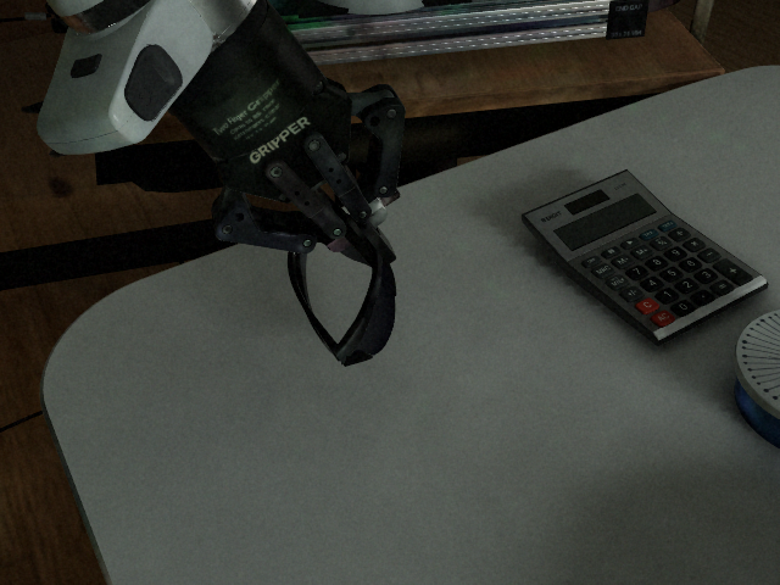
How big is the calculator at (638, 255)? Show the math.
Actual size ~ 14.2 cm
Endpoints: (562, 196), (715, 315)
Apparent size = sqrt((715 - 562)**2 + (315 - 196)**2) = 194 px
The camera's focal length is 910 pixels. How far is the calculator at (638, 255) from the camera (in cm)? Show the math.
Depth = focal length * actual size / apparent size = 910 * 14.2 / 194 = 66.6 cm
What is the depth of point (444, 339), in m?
0.600
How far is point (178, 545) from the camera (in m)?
0.487
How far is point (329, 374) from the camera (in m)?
0.581
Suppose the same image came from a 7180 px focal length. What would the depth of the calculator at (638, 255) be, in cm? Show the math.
Depth = focal length * actual size / apparent size = 7180 * 14.2 / 194 = 525.5 cm
